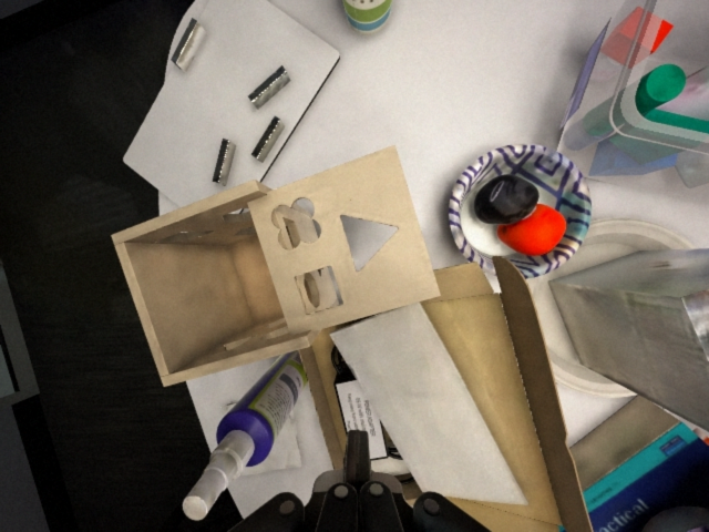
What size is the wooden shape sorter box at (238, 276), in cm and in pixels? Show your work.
Actual span ≈ 25.2 cm
Edges: (137, 311), (417, 217)
Span in pixels = sqrt((417 - 137)^2 + (311 - 217)^2) = 295 px
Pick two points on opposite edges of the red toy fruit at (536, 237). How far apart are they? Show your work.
Actual span ≈ 4.7 cm
Edges: (525, 216), (545, 253)
Span in pixels = sqrt((545 - 525)^2 + (253 - 216)^2) = 42 px
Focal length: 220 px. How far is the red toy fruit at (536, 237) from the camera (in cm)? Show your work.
Distance from the camera = focal length * actual span / span in pixels = 220 * 4.7 / 42 = 24.6 cm
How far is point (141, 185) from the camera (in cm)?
118.2
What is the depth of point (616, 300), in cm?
20.5
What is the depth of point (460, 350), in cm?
23.5
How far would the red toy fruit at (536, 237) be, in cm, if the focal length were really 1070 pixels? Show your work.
Distance from the camera = focal length * actual span / span in pixels = 1070 * 4.7 / 42 = 119.7 cm
